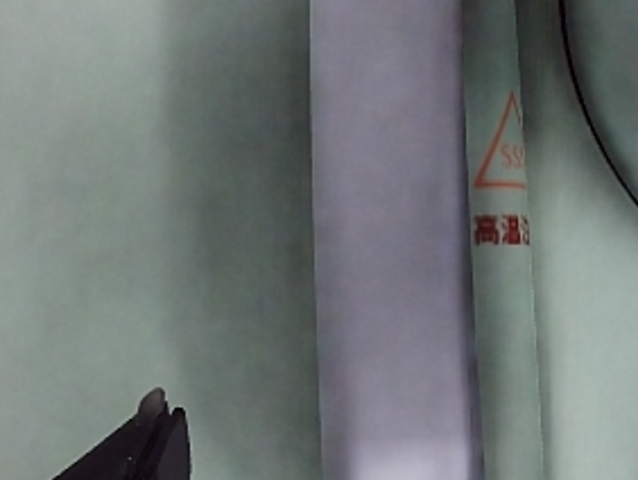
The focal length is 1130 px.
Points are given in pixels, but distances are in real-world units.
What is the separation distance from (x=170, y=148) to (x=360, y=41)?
53mm

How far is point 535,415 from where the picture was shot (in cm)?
20.2

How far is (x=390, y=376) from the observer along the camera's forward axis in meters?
0.162

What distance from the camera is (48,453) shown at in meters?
0.205

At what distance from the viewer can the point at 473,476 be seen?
162mm

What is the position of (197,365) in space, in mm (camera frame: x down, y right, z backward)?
(22, -21, -203)

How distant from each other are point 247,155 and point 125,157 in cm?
2.2

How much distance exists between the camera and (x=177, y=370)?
20.3 cm

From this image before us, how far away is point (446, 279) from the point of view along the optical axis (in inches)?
6.44

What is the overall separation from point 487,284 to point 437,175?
0.135 feet

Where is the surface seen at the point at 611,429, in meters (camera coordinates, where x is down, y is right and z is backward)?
(0.038, 0.059, -0.230)

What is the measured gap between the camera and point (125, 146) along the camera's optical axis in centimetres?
20.7

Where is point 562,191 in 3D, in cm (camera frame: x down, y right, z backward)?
(-1.0, 5.1, -23.4)

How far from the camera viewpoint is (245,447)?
0.201 m

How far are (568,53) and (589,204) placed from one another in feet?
0.112

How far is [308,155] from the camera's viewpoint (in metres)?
0.204

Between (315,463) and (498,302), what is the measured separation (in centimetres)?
4.2
